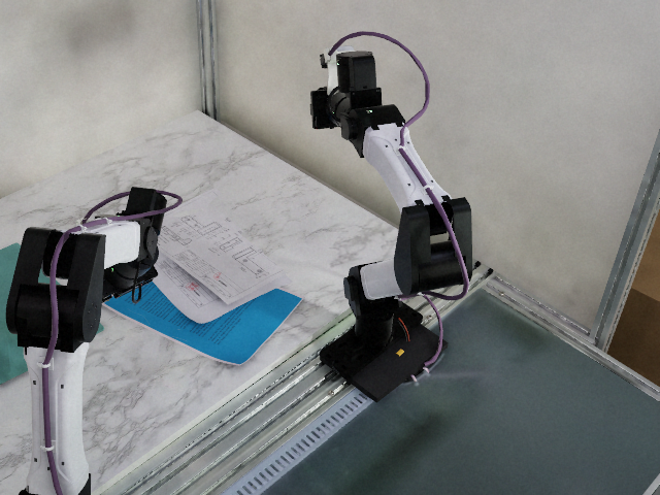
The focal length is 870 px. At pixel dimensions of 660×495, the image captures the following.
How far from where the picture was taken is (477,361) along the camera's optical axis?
4.862 feet

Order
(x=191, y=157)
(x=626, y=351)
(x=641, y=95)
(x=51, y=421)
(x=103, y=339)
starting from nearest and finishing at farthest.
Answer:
(x=51, y=421)
(x=641, y=95)
(x=103, y=339)
(x=626, y=351)
(x=191, y=157)

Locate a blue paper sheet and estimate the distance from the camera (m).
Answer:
(240,339), 1.490 m

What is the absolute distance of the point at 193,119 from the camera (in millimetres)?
2026

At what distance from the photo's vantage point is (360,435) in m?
1.350

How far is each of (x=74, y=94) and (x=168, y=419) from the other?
76.5 centimetres

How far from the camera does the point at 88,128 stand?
1846 mm

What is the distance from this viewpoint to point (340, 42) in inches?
53.77

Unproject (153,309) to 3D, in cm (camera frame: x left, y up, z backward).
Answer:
(31.2, -11.0, -153.8)

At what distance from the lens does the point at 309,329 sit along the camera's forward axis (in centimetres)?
152.1

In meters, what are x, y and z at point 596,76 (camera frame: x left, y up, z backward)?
(-0.409, 0.262, -1.337)

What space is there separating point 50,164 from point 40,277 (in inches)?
13.00

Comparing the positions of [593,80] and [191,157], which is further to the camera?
[191,157]

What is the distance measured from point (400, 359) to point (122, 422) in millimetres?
461

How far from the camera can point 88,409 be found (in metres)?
1.363

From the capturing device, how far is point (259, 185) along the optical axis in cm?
184.0

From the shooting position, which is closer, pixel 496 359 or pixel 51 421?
pixel 51 421

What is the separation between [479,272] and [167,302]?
585 millimetres

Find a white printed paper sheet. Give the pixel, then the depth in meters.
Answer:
(215, 250), 1.668 meters
